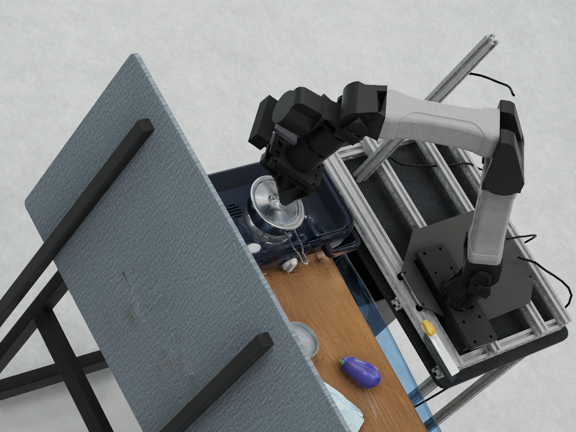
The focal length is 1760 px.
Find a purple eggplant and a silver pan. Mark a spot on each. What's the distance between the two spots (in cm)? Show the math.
Purple eggplant: at (358, 368), depth: about 286.2 cm
Silver pan: at (281, 232), depth: about 288.0 cm
Gap across the image: about 25.4 cm
Depth gap = 288.0 - 286.2 = 1.8 cm
Distance = sqrt(gap across the image^2 + depth gap^2) = sqrt(25.4^2 + 1.8^2) = 25.5 cm
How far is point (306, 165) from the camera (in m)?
2.772
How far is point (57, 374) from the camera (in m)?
3.385
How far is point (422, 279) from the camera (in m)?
3.065
